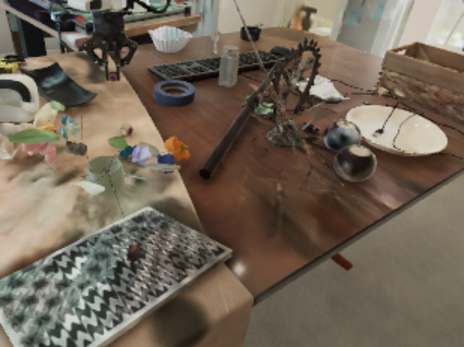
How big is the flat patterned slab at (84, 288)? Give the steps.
True size ≈ 25.9 cm
Edge pixels: (10, 341), (178, 222)
Size in pixels = √((178 − 10)² + (341 − 222)²) = 206 px
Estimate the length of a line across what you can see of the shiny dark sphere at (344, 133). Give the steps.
True size ≈ 7.6 cm
Edge pixels: (323, 140), (359, 129)
Size in pixels = √((359 − 323)² + (140 − 129)²) = 38 px
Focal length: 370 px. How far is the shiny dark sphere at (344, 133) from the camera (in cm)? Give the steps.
Depth = focal length × true size / size in pixels = 370 × 7.6 / 38 = 74.0 cm
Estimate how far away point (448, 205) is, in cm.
190.2
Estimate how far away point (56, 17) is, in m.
1.22
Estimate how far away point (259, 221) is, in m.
0.61
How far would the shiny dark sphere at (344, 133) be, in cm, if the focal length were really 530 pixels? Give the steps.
Depth = focal length × true size / size in pixels = 530 × 7.6 / 38 = 106.0 cm
